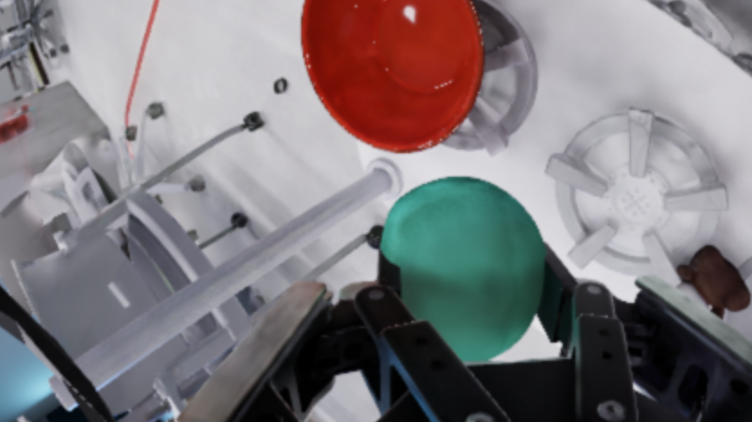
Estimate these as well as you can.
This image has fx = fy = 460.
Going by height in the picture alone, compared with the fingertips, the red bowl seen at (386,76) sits higher.
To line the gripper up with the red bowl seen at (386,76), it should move 1 inch left and 2 inches up.
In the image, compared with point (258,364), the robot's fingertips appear higher.
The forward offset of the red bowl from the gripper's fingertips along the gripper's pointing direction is 9 inches.
